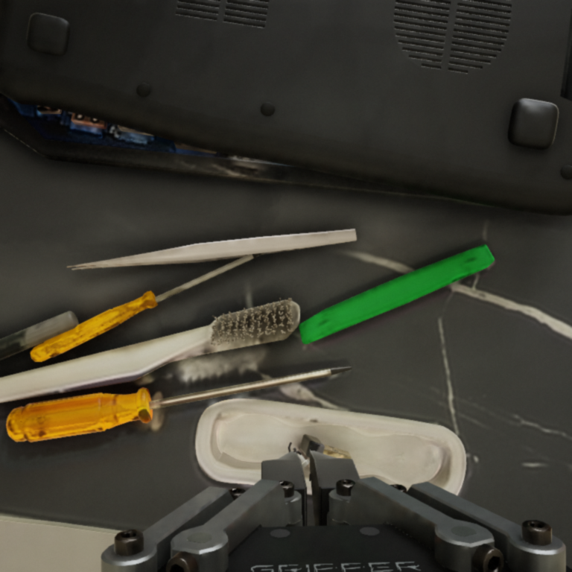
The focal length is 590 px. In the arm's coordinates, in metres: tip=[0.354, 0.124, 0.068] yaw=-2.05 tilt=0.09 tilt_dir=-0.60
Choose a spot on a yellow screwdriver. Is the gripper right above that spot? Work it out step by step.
Yellow screwdriver: at (103, 406)
Spot straight below the gripper: (294, 438)
Gap right in the picture ≈ -0.076 m
Gap up in the picture ≈ 0.020 m
Picture right, in the arm's axes = (cos(yaw), sin(yaw)) = (cos(-2.05), sin(-2.05)) = (-0.461, -0.887)
Picture up, in the arm's axes = (-sin(yaw), cos(yaw)) = (0.887, -0.461)
Move = gap right × picture right + gap up × picture up = -0.076 × (-0.461, -0.887) + 0.020 × (0.887, -0.461) = (0.053, 0.058) m
New position = tip + move = (0.354, 0.124) + (0.053, 0.058) = (0.407, 0.182) m
Distance to move = √(0.053² + 0.058²) = 0.079 m
Lined up (within 0.02 m)? 0.079 ≥ 0.02, so no
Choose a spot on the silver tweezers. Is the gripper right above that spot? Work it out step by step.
Silver tweezers: at (202, 254)
Spot straight below the gripper: (294, 438)
Gap right in the picture ≈ -0.037 m
Gap up in the picture ≈ 0.081 m
Picture right, in the arm's axes = (cos(yaw), sin(yaw)) = (cos(-2.05), sin(-2.05)) = (-0.461, -0.887)
Picture up, in the arm's axes = (-sin(yaw), cos(yaw)) = (0.887, -0.461)
Move = gap right × picture right + gap up × picture up = -0.037 × (-0.461, -0.887) + 0.081 × (0.887, -0.461) = (0.089, -0.005) m
New position = tip + move = (0.354, 0.124) + (0.089, -0.005) = (0.443, 0.119) m
Distance to move = √(0.089² + (-0.005)²) = 0.089 m
Lined up (within 0.02 m)? 0.089 ≥ 0.02, so no
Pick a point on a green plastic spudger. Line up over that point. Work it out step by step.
Green plastic spudger: at (349, 313)
Spot straight below the gripper: (294, 438)
Gap right in the picture ≈ 0.023 m
Gap up in the picture ≈ 0.056 m
Picture right, in the arm's axes = (cos(yaw), sin(yaw)) = (cos(-2.05), sin(-2.05)) = (-0.461, -0.887)
Picture up, in the arm's axes = (-sin(yaw), cos(yaw)) = (0.887, -0.461)
Move = gap right × picture right + gap up × picture up = 0.023 × (-0.461, -0.887) + 0.056 × (0.887, -0.461) = (0.039, -0.046) m
New position = tip + move = (0.354, 0.124) + (0.039, -0.046) = (0.393, 0.078) m
Distance to move = √(0.039² + (-0.046)²) = 0.060 m
Lined up before the move (within 0.02 m)? 0.060 ≥ 0.02, so no
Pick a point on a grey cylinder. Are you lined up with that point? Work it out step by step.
Grey cylinder: at (16, 345)
Spot straight below the gripper: (294, 438)
Gap right in the picture ≈ -0.112 m
Gap up in the picture ≈ 0.044 m
Picture right, in the arm's axes = (cos(yaw), sin(yaw)) = (cos(-2.05), sin(-2.05)) = (-0.461, -0.887)
Picture up, in the arm's axes = (-sin(yaw), cos(yaw)) = (0.887, -0.461)
Move = gap right × picture right + gap up × picture up = -0.112 × (-0.461, -0.887) + 0.044 × (0.887, -0.461) = (0.091, 0.079) m
New position = tip + move = (0.354, 0.124) + (0.091, 0.079) = (0.445, 0.203) m
Distance to move = √(0.091² + 0.079²) = 0.121 m
Lined up (within 0.02 m)? 0.121 ≥ 0.02, so no
